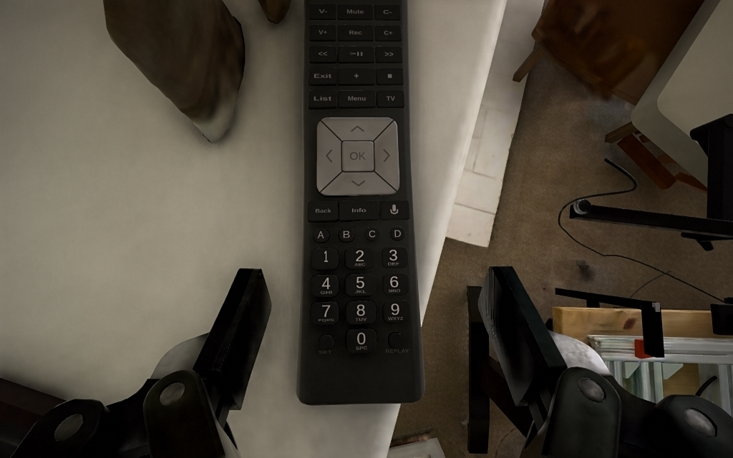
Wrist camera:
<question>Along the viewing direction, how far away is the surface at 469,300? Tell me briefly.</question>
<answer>The camera is separated from the surface at 469,300 by 1212 mm.</answer>
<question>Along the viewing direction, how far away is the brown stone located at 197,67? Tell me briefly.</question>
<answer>The camera is separated from the brown stone located at 197,67 by 124 mm.</answer>
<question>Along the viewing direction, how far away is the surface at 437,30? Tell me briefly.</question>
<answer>The camera is separated from the surface at 437,30 by 163 mm.</answer>
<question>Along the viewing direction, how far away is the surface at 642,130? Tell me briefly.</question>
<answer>The camera is separated from the surface at 642,130 by 1070 mm.</answer>
